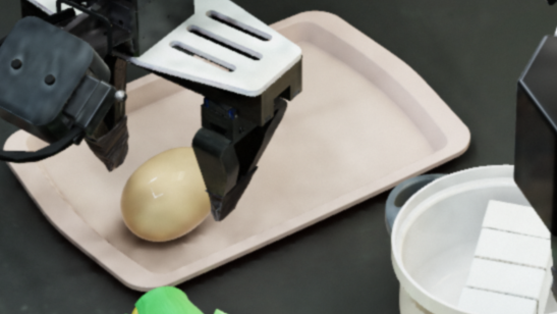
- Along the viewing direction, how far away is the surface at <550, 111>?
- 1.0 metres
- in the picture how much farther away the surface at <1, 27> is than the surface at <538, 153>
- 0.8 metres
- Tell me the distance between the camera and the surface at <463, 99>.
- 1.7 metres
- Is the surface at <232, 190> out past 0.79 metres from the camera? Reply YES or NO.
- YES
